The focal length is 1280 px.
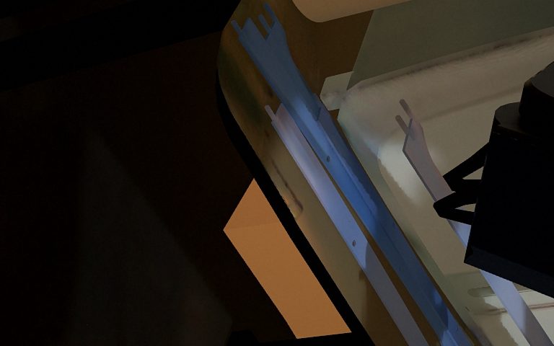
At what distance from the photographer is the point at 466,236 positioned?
1057 millimetres

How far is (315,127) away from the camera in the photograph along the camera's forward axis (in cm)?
120.7

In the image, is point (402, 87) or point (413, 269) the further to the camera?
point (413, 269)

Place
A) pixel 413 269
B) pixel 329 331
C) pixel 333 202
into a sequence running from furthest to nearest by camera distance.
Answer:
pixel 329 331 > pixel 413 269 > pixel 333 202

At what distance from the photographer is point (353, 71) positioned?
123.7 cm

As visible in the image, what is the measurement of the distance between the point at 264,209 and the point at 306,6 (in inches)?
35.95

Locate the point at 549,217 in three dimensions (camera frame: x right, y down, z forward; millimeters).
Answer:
(134, 22, 633)

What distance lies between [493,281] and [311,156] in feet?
0.706

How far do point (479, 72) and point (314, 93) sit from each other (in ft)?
0.545

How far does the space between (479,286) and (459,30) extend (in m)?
0.284

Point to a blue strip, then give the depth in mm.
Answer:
[349, 189], 1242 mm

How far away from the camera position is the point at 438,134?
1183 mm

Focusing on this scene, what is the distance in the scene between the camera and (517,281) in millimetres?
671

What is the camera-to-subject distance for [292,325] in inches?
87.54

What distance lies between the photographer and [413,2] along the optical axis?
1.258 m

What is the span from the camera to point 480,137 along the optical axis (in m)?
1.169

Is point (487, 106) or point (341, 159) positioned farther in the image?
point (341, 159)

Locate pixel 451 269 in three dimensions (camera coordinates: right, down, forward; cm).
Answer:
(17.7, 9.8, 129.9)
